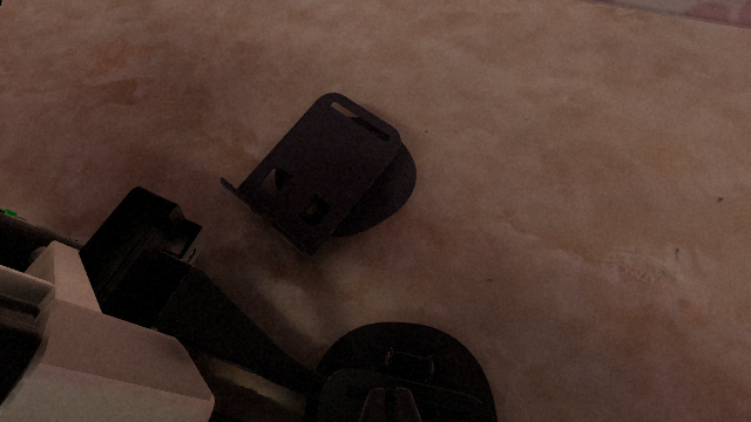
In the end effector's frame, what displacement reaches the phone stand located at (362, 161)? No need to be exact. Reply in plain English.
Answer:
From the current fingertip position, the phone stand located at (362, 161) is reached by moving 1 cm to the left, 5 cm up and 10 cm forward.
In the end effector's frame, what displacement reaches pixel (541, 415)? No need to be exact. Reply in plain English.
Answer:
From the current fingertip position, pixel (541, 415) is reached by moving 7 cm to the right, 5 cm down and 3 cm forward.
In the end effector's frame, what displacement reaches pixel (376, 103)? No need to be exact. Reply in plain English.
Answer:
From the current fingertip position, pixel (376, 103) is reached by moving 1 cm to the left, 7 cm up and 17 cm forward.
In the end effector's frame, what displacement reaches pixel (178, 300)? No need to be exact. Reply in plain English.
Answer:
From the current fingertip position, pixel (178, 300) is reached by moving 6 cm to the left, 3 cm up and 1 cm forward.
